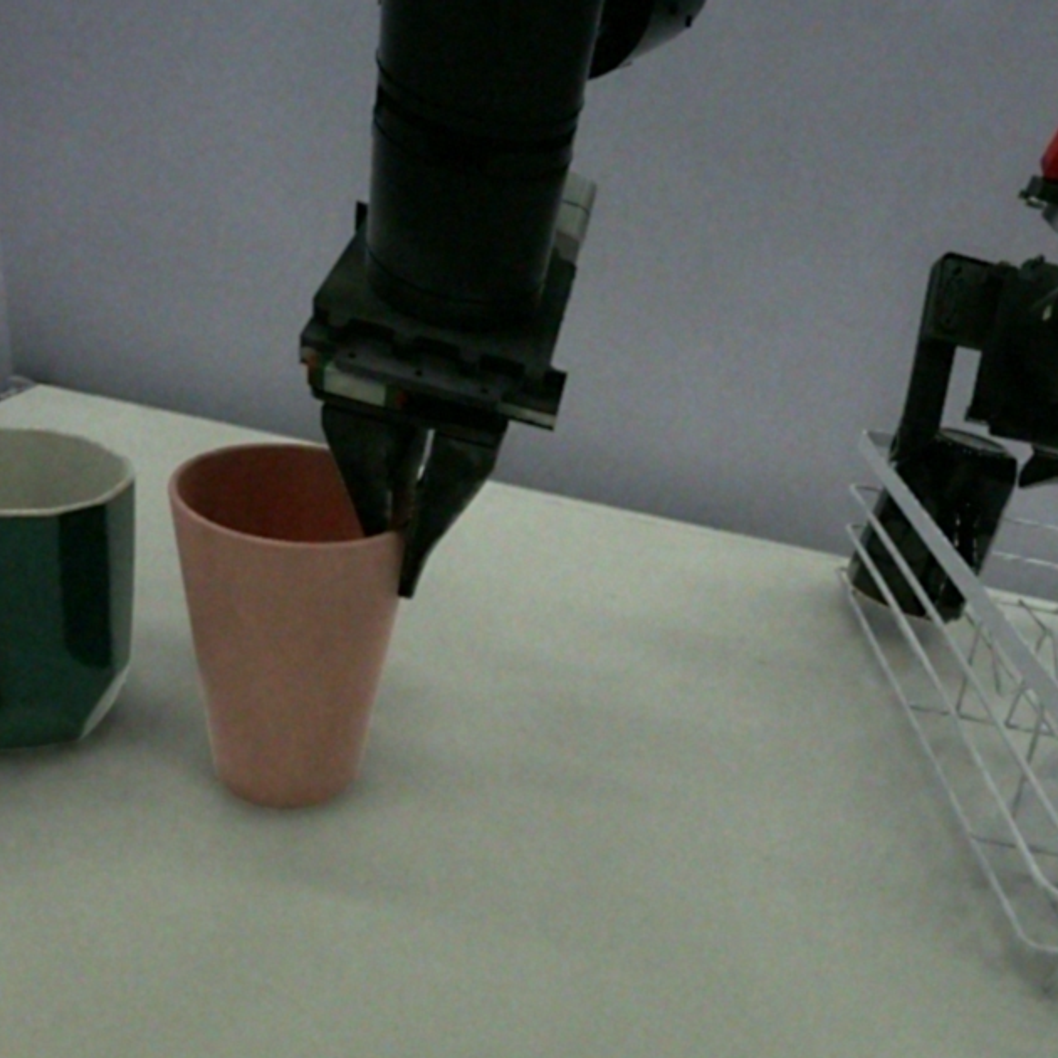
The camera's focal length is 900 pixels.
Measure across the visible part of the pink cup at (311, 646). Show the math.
True span ≈ 14.4 cm
Opposite edges: (278, 443), (336, 795)
Span in pixels = √((336 - 278)² + (795 - 443)²) = 357 px
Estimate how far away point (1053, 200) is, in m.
0.50
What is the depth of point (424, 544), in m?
0.31
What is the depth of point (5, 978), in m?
0.28
